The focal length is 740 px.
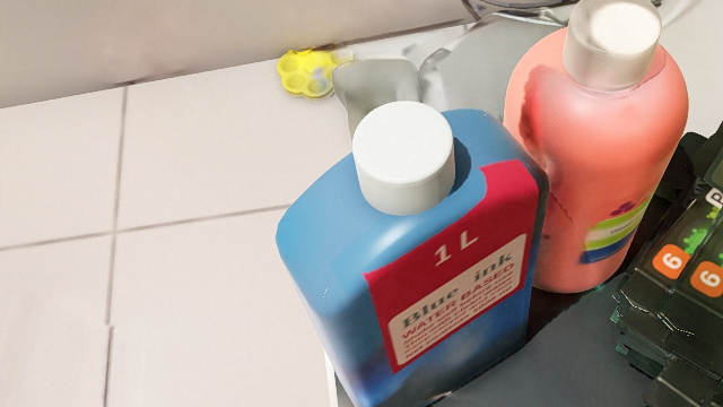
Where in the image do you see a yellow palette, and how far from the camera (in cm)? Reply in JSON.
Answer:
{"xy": [304, 76], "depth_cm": 86.6}

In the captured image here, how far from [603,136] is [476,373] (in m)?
0.16

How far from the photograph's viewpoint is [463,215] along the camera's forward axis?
0.26 m

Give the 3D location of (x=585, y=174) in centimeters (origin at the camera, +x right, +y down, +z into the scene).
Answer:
(9.5, -1.2, 31.4)

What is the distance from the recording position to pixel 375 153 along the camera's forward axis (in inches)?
9.56

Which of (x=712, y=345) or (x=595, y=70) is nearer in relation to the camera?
(x=595, y=70)

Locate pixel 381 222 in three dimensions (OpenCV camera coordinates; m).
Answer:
(0.007, 0.006, 0.255)

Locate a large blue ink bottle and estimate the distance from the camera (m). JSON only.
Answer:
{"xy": [447, 323], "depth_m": 0.327}

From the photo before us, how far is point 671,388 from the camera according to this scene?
1.196ft

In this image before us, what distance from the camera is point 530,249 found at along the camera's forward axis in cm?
31.1

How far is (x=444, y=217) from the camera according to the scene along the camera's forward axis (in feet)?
0.83

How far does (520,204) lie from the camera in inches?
10.67

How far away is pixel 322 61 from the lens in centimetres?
87.8

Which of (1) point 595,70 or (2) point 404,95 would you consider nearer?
(1) point 595,70

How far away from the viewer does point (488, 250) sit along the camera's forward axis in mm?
288

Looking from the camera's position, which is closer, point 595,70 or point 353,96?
point 595,70

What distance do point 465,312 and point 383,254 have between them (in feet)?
0.30

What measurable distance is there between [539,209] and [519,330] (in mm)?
122

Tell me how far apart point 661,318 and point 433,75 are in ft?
1.48
